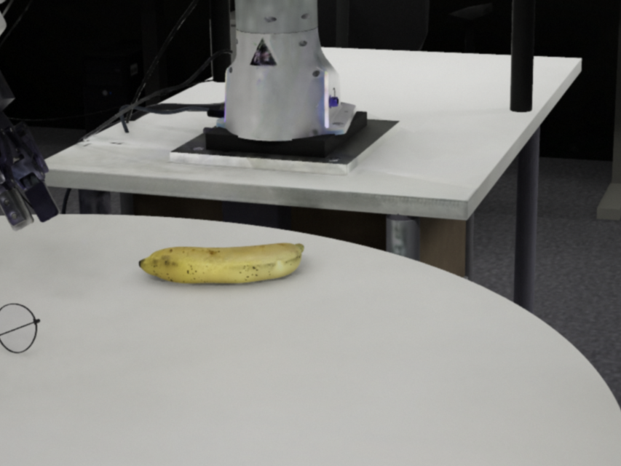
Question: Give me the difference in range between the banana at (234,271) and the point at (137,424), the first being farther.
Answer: About 1.1 ft.

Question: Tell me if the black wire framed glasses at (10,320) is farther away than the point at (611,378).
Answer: No.

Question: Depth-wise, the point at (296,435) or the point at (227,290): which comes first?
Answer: The point at (296,435).

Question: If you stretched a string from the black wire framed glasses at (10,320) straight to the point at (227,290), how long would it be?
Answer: About 0.8 ft.

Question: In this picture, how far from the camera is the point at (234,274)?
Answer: About 4.7 ft.

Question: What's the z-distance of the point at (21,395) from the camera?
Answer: About 3.9 ft.

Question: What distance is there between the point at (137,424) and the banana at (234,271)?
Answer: About 1.1 ft.

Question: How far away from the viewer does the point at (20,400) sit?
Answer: About 3.8 ft.

